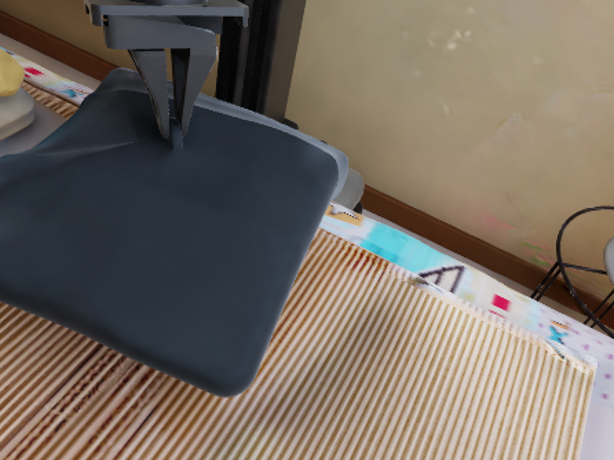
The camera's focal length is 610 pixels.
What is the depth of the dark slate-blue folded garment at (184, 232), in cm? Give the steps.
Actual size ≈ 23.6 cm
Edges: (2, 156), (295, 279)
Size in the image = √((295 − 2)² + (279 − 156)²) = 318 px
Distance from the camera = focal length × actual size ÷ size in the image = 610 × 23.6 ÷ 318 = 45.3 cm
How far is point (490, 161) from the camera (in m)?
1.296
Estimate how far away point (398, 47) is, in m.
1.228
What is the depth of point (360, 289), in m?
0.597
